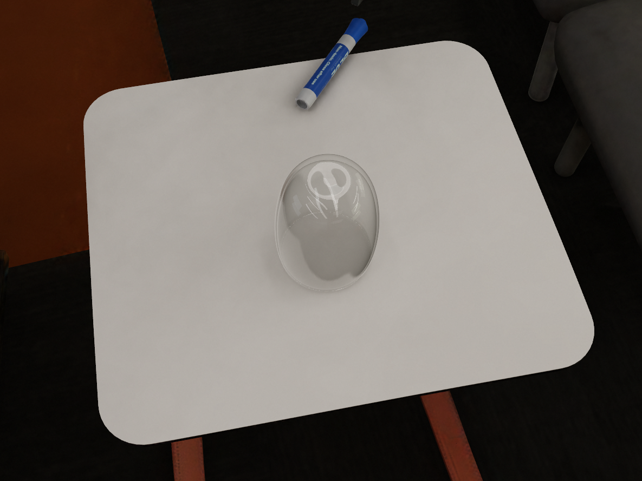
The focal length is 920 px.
the blue marker at 317,80 or the clear glass at 322,256 farther away: The blue marker
measured depth of the spot at 77,6: 176.8 cm
the spot at 258,180 distance to camera: 84.9 cm
the spot at 600,29 distance from viewpoint: 120.1 cm
closest to lens, the spot at 472,389 or the spot at 429,208: The spot at 429,208
the spot at 168,302 distance to camera: 78.9 cm
